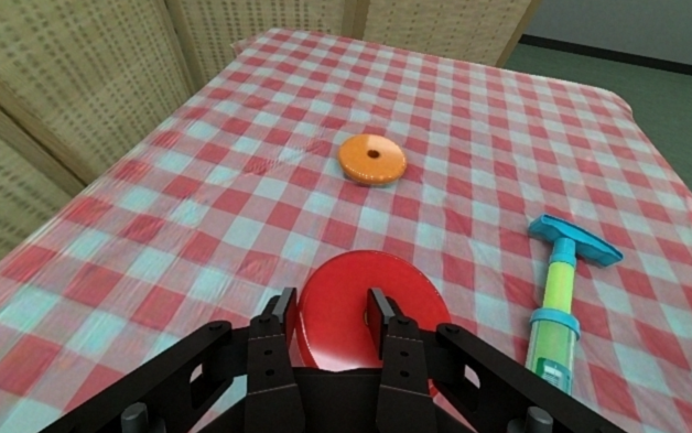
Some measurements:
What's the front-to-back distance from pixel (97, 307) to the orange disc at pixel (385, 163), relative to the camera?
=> about 0.128 metres
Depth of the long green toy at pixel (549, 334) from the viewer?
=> about 0.201 metres
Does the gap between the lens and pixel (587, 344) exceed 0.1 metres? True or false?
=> true
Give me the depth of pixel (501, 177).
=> about 0.350 metres
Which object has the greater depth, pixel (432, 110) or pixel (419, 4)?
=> pixel (419, 4)
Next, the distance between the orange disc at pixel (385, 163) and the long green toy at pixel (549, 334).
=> about 0.221 metres
